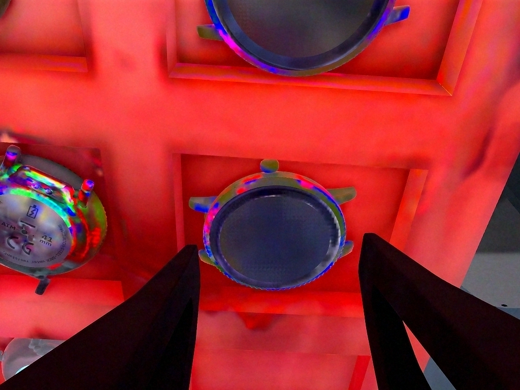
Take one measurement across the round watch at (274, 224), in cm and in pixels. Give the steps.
Real size ≈ 4.1 cm
Opposite edges: (204, 220), (345, 229)
Size in pixels = √((345 − 204)² + (229 − 220)²) = 141 px
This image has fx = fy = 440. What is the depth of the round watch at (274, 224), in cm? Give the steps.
Depth = focal length × real size ÷ size in pixels = 440 × 4.1 ÷ 141 = 12.8 cm
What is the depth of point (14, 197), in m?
0.123
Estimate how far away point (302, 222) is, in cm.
12.6
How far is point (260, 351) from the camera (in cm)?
17.4
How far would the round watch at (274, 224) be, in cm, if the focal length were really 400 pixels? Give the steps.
Depth = focal length × real size ÷ size in pixels = 400 × 4.1 ÷ 141 = 11.6 cm
